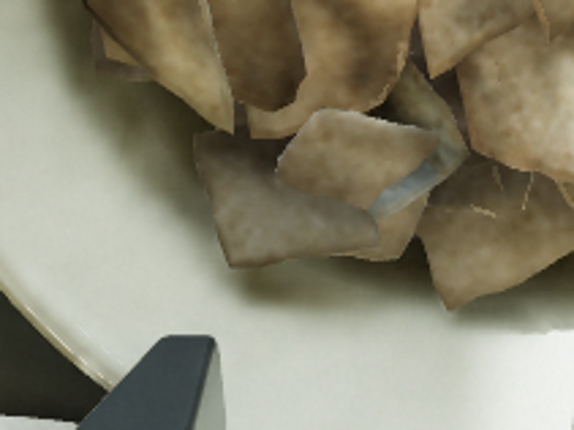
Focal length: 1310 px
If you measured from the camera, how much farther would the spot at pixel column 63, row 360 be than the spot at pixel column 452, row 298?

39 mm.

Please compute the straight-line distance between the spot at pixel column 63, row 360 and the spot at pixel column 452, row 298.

66 mm.

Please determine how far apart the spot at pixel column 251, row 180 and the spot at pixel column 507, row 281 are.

32 mm.

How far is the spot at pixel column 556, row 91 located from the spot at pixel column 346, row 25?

24 mm.

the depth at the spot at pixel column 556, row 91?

142 mm.

